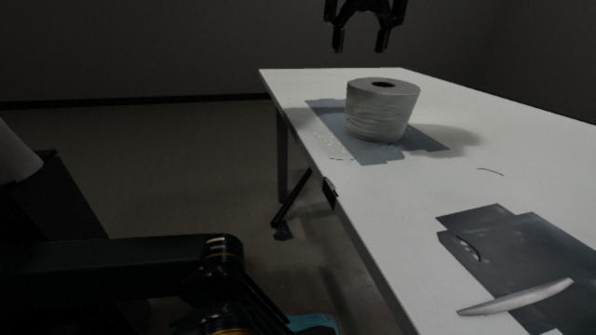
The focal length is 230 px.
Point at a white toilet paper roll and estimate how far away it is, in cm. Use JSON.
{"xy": [370, 119], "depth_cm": 43.2}
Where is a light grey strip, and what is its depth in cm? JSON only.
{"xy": [518, 299], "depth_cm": 20.2}
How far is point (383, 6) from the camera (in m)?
0.377
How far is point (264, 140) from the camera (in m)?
2.080
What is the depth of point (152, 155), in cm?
179.8
